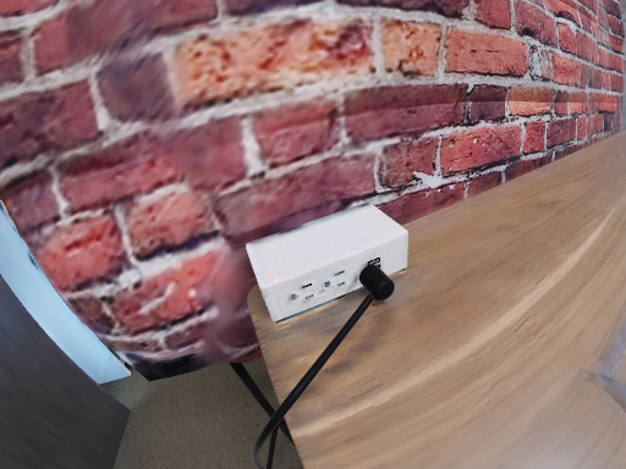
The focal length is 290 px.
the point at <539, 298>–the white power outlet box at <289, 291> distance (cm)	22.9
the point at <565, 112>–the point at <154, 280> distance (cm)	77.7
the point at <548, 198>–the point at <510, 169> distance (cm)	9.0
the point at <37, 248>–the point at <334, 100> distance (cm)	31.5
